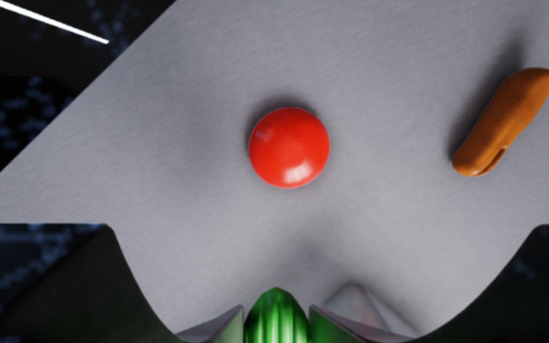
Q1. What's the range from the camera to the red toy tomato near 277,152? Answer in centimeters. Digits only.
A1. 15.4

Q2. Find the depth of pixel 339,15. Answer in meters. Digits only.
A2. 0.152

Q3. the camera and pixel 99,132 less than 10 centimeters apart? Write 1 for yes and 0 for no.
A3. 0

